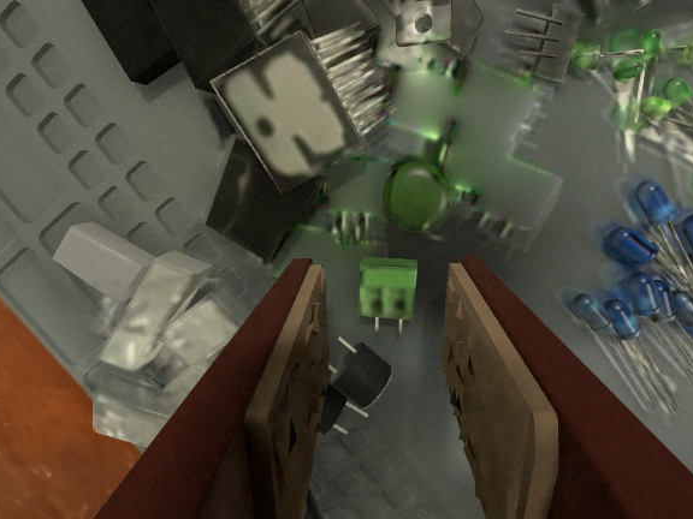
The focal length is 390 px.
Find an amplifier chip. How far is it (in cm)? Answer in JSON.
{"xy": [298, 127], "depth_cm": 7.6}
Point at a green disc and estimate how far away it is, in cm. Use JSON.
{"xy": [403, 196], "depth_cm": 8.0}
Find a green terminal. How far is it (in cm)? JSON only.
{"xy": [383, 284], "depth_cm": 8.3}
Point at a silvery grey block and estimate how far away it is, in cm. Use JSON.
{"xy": [149, 314], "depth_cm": 9.0}
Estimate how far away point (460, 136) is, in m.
0.081
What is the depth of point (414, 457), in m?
0.102
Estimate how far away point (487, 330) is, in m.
0.046
